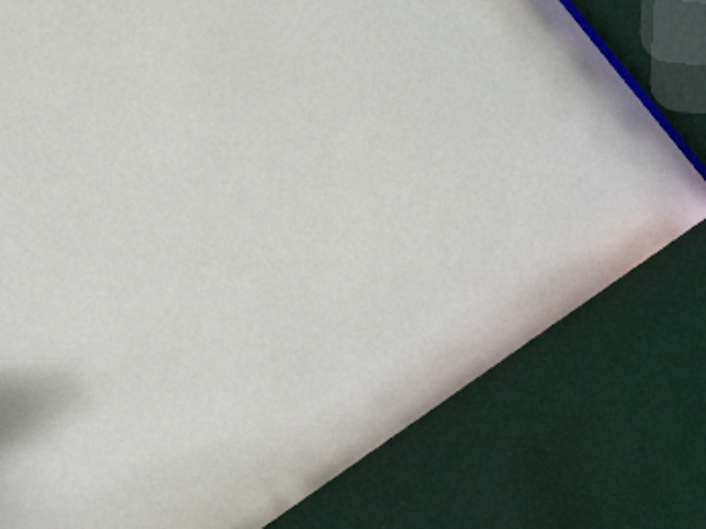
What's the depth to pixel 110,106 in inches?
8.0 in.
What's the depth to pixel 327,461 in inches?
7.6 in.
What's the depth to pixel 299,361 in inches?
7.7 in.
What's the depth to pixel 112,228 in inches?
7.9 in.
